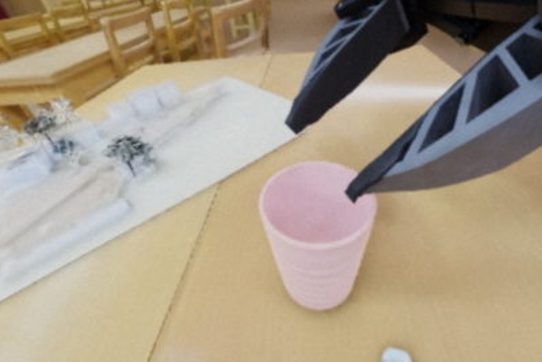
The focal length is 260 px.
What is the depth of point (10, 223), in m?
0.314
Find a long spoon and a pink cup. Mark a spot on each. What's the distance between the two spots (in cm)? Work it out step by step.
Long spoon: pixel (390, 359), depth ≈ 17.9 cm
Pink cup: pixel (309, 266), depth ≈ 16.4 cm
Difference in the image plane ≈ 9.2 cm
Depth difference = 17.9 - 16.4 = 1.5 cm
Total distance = sqrt(difference in the image plane^2 + depth difference^2) = sqrt(9.2^2 + 1.5^2) = 9.3 cm
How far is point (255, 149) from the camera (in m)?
0.408
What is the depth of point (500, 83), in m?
0.084
